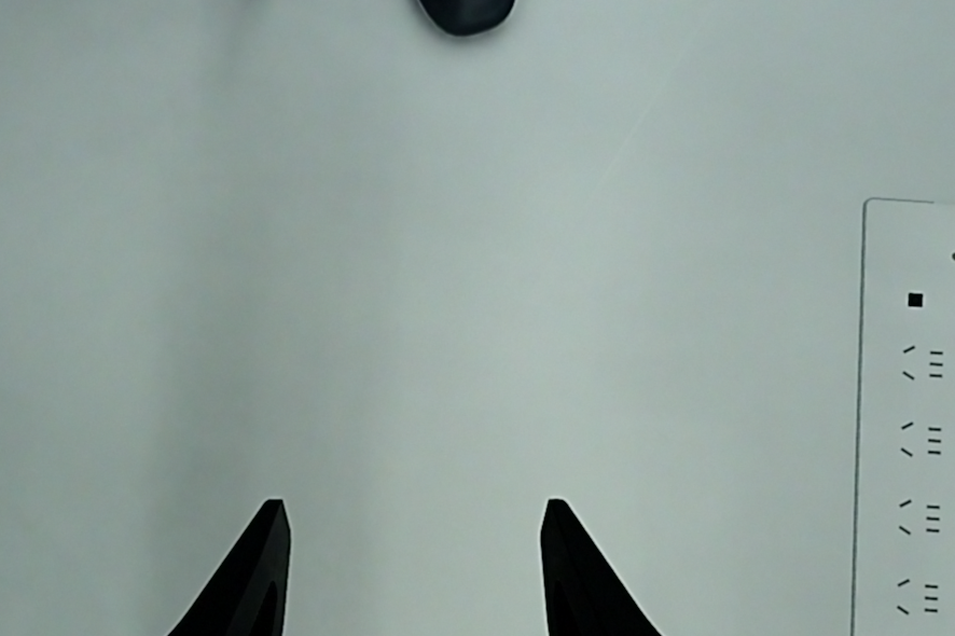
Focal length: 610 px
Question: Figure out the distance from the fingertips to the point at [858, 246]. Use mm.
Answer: around 345 mm

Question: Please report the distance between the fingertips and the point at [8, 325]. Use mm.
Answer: around 323 mm

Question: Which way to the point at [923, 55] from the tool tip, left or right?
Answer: right

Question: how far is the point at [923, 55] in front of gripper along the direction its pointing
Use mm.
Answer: around 307 mm

